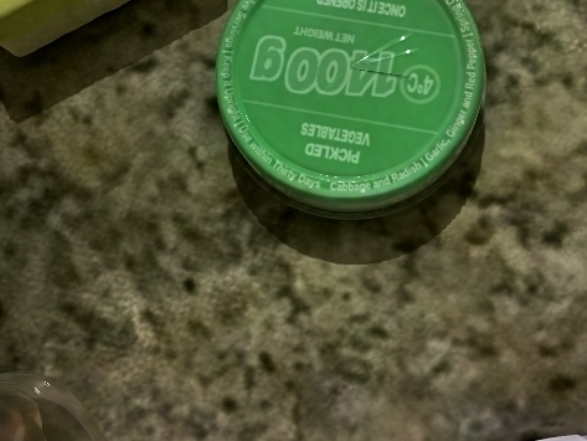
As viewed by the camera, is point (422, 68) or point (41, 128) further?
point (41, 128)

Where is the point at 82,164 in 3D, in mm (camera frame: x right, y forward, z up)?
(-59, 225, 16)

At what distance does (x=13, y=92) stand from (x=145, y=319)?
7.6 cm

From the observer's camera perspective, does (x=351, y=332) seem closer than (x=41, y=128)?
Yes

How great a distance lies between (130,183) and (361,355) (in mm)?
80

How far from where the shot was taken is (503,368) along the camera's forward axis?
0.201 meters

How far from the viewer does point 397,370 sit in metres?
0.204

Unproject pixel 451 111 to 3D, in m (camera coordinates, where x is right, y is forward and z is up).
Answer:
(0.040, 0.198, 0.028)

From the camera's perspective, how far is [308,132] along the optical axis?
0.662ft

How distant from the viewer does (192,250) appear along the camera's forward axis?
21.7cm

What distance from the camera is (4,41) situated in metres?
0.220

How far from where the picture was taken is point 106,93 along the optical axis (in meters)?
0.227

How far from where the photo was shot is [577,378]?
0.198 m

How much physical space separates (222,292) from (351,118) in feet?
0.192

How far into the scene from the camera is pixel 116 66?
9.00 inches

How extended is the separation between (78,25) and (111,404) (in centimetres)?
10.7

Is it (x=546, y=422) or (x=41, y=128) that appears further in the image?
(x=41, y=128)

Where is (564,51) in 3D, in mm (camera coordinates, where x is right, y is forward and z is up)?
(75, 213, 47)

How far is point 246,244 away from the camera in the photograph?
21.5 centimetres

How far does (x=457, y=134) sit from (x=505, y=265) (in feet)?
0.125

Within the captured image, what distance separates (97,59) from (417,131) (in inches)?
3.77
